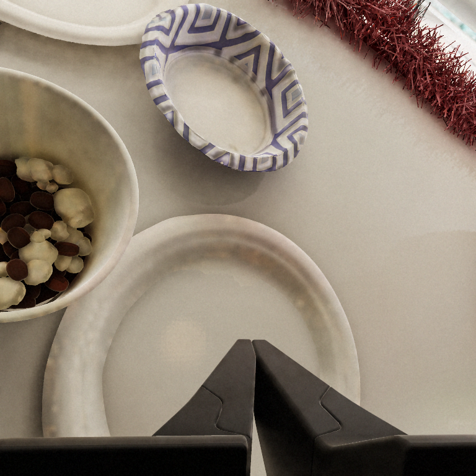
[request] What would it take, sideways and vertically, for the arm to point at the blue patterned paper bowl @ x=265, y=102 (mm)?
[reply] Needs 37 millimetres to the right and 115 millimetres up to point at the blue patterned paper bowl @ x=265, y=102.
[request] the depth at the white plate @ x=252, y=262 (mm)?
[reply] Approximately 286 millimetres.
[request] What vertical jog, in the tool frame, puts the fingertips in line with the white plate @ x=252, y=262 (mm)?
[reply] The TCP, moving up or down in the gripper's frame to center on the white plate @ x=252, y=262, needs to go 20 millimetres down.
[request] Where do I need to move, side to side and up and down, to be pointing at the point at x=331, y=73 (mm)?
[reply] Just 127 millimetres to the right and 162 millimetres up.
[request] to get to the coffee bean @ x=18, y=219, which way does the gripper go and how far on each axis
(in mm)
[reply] About 99 millimetres to the left, 32 millimetres up and 67 millimetres forward.
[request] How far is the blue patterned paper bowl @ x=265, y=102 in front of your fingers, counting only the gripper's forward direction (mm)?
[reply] About 261 millimetres along the axis.
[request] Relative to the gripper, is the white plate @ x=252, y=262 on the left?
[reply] No
